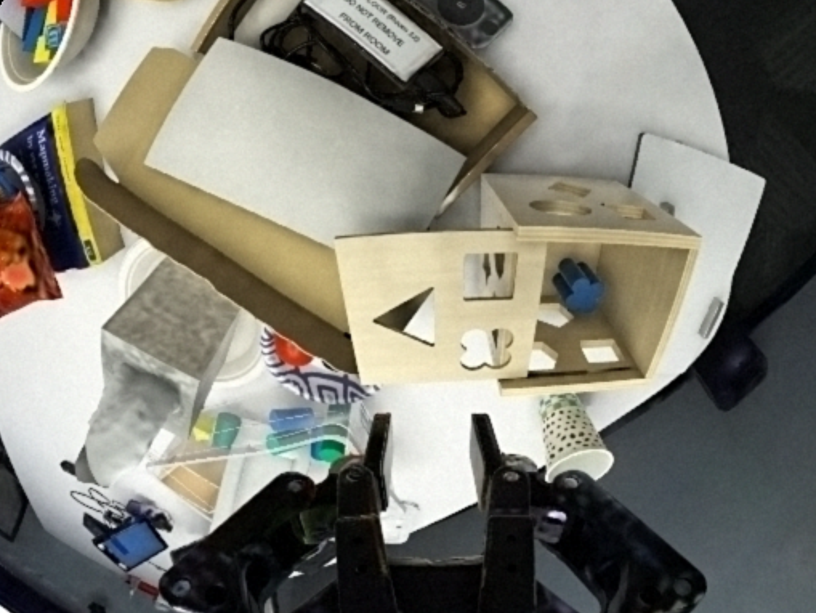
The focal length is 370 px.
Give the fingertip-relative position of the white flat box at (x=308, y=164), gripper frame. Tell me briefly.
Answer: That's 9.0 cm left, 13.1 cm up and 14.3 cm forward.
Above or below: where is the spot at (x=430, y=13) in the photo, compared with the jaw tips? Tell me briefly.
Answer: In the photo, the spot at (x=430, y=13) is above the jaw tips.
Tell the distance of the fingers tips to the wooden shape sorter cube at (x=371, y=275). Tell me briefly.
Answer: It measures 11.8 cm.
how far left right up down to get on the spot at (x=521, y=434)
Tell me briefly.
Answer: Go 14.4 cm right and 22.6 cm down.
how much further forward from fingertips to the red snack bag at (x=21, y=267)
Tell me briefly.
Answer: Approximately 9.4 cm.
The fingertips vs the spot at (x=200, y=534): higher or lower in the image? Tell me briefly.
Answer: The fingertips are higher in the image.
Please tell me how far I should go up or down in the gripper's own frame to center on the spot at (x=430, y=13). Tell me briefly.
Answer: That's 26.4 cm up, gripper frame.
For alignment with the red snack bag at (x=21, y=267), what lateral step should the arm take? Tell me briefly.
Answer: That's 41.9 cm left.
